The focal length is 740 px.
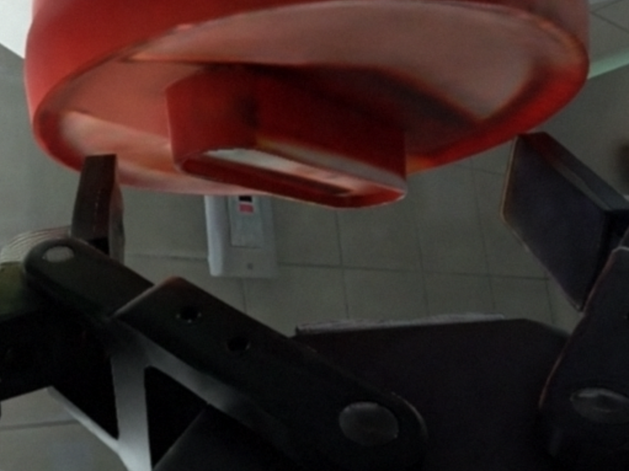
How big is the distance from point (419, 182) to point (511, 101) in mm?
561

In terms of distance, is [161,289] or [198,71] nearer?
[161,289]

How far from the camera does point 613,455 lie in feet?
0.264

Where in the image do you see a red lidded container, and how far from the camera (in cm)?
(329, 27), 13.0 cm

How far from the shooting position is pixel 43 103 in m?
0.139

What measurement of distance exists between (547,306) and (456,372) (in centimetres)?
79.9

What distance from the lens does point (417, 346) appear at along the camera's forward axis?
0.332 ft

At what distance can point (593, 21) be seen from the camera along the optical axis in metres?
0.758

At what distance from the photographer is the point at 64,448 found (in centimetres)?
41.9

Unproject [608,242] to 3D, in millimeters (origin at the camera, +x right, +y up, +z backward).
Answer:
(50, -1, -139)

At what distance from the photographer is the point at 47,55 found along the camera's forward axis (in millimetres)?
132

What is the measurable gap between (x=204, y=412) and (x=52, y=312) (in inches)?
1.35

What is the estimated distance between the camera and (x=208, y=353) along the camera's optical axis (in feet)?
0.285

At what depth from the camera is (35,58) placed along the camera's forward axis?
0.138m

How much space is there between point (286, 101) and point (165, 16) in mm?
38

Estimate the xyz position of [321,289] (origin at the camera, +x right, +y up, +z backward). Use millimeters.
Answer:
(4, -44, -607)

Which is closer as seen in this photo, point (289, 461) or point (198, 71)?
point (289, 461)
